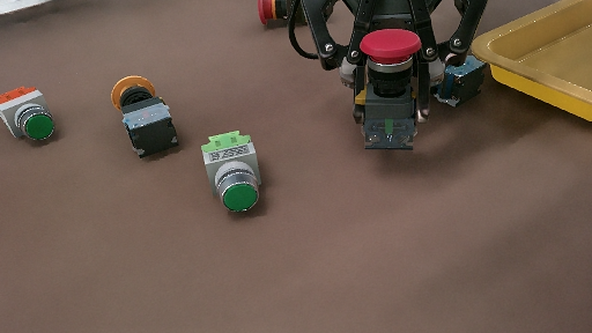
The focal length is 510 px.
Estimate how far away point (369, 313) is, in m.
0.282
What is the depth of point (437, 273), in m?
0.300
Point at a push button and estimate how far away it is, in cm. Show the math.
Pixel: (224, 179)
Edges: (208, 178), (257, 166)
Size in the image = sqrt((257 - 208)^2 + (178 - 166)^2) = 50 px
True size ≈ 3.6 cm
Distance = focal length * true size / size in the image = 510 * 3.6 / 50 = 36.7 cm
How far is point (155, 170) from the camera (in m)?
0.407
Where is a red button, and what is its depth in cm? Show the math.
Pixel: (384, 59)
Edges: (384, 149), (389, 28)
Size in the image = sqrt((389 - 384)^2 + (149 - 28)^2) = 121 px
True size ≈ 8.2 cm
Distance = focal length * true size / size in the image = 510 * 8.2 / 121 = 34.6 cm
